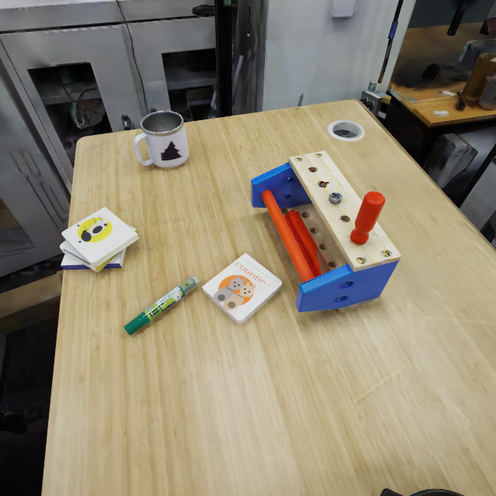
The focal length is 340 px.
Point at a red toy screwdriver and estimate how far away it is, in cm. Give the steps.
Location: (373, 201)
Endpoints: (358, 213), (375, 221)
Size in pixels = sqrt((375 - 358)^2 + (221 - 213)^2) = 19 px
Actual size ≈ 2.4 cm
Depth = focal length * actual size / size in pixels = 340 * 2.4 / 19 = 42.9 cm
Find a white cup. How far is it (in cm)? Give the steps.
Location: (164, 140)
Endpoints: (155, 111), (164, 168)
Size in pixels = sqrt((164 - 155)^2 + (168 - 111)^2) = 58 px
Actual size ≈ 12.1 cm
Depth = focal length * actual size / size in pixels = 340 * 12.1 / 58 = 70.9 cm
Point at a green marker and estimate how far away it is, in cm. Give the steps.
Location: (170, 299)
Endpoints: (147, 316), (197, 278)
Size in pixels = sqrt((197 - 147)^2 + (316 - 278)^2) = 63 px
Actual size ≈ 9.7 cm
Depth = focal length * actual size / size in pixels = 340 * 9.7 / 63 = 52.3 cm
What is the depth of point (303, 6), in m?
1.113
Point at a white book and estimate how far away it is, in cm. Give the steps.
Location: (240, 278)
Endpoints: (219, 307), (264, 267)
Size in pixels = sqrt((264 - 219)^2 + (307 - 267)^2) = 60 px
Actual size ≈ 10.1 cm
Depth = focal length * actual size / size in pixels = 340 * 10.1 / 60 = 57.2 cm
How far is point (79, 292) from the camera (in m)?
0.563
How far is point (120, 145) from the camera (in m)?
0.822
